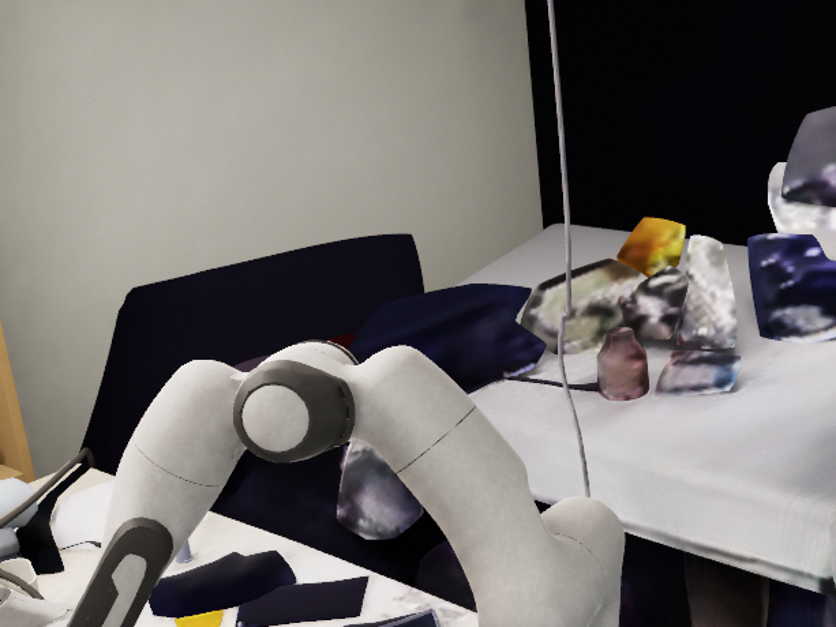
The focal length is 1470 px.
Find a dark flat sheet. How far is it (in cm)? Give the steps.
Pixel: (329, 605)
Edge pixels: (237, 612), (363, 595)
Span in pixels = √((363 - 237)² + (612 - 595)²) = 127 px
True span ≈ 19.4 cm
Depth = focal length × true span / span in pixels = 1470 × 19.4 / 127 = 224.6 cm
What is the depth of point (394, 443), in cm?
148.3
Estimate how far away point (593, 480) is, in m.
2.71
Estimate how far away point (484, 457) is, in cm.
148.4
